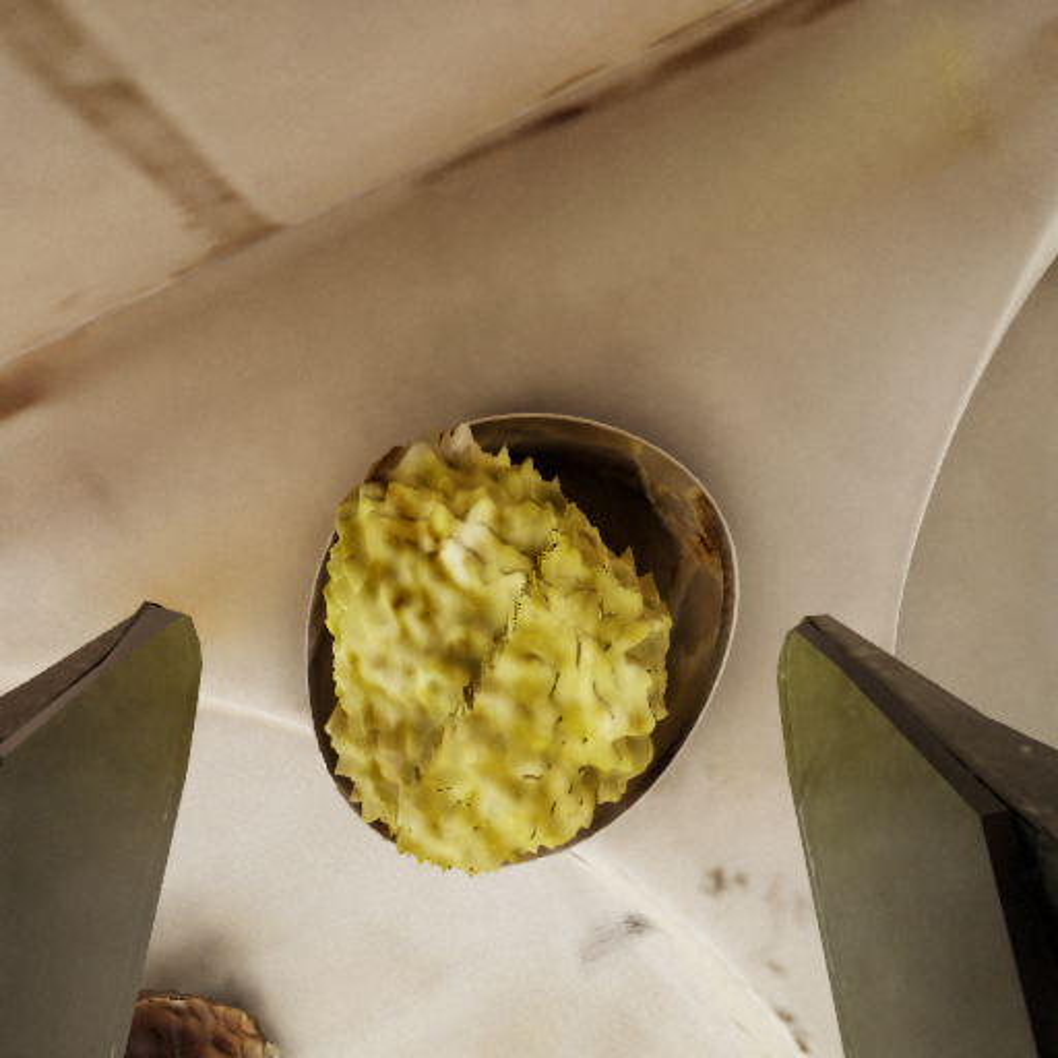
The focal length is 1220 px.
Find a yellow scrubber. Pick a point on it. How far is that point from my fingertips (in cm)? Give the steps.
Where the fingertips would meet: pixel (485, 604), depth ≈ 14.2 cm
Yellow scrubber: pixel (437, 587), depth ≈ 21.5 cm
Ahead = object depth - fingertip depth = 21.5 - 14.2 = 7.3 cm
Right of the fingertips ≈ -1.1 cm
Down from the fingertips ≈ 0.2 cm
Distance = √(ahead² + right² + down²) = √(7.3² + (-1.1)² + 0.2²) = 7.4 cm
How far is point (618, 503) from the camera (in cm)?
25.9
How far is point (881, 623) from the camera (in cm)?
26.9
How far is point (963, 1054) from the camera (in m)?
0.094
